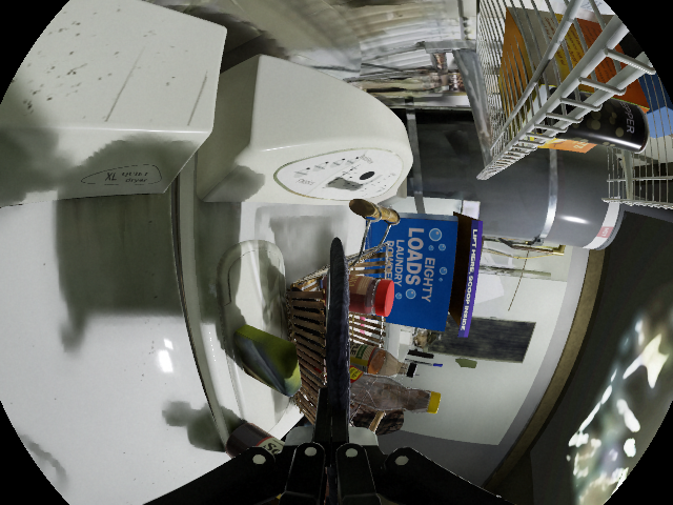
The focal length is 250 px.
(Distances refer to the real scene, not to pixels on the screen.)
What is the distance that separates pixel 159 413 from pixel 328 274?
0.820 feet

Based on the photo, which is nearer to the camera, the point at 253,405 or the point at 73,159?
the point at 73,159

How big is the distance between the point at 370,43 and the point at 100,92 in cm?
60.2

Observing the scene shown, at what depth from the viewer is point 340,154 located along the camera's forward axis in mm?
261

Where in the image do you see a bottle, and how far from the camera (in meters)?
(372, 385), 0.365 meters

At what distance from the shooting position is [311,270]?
0.430 metres

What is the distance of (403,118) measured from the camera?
3.522 ft

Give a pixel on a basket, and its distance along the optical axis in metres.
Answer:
(305, 293), 0.319 metres

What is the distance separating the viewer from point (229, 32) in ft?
1.180

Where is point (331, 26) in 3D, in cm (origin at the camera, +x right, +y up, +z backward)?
(-1.0, 48.5, -39.2)

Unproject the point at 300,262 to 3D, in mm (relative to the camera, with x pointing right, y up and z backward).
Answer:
(-57, -16, -396)

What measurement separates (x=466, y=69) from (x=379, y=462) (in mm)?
641

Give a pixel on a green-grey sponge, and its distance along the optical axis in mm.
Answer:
(262, 364), 254 mm

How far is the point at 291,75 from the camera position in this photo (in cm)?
18.8

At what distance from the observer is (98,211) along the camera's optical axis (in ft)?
0.441

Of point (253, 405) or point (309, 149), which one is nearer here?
point (309, 149)

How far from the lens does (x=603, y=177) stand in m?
0.517

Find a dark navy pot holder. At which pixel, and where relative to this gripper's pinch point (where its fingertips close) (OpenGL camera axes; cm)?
(340,331), offset (0.4, 4.5, 1.4)

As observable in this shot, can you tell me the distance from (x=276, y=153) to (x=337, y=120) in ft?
0.242

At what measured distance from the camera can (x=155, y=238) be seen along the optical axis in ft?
0.612

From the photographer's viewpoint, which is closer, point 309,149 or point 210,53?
point 210,53
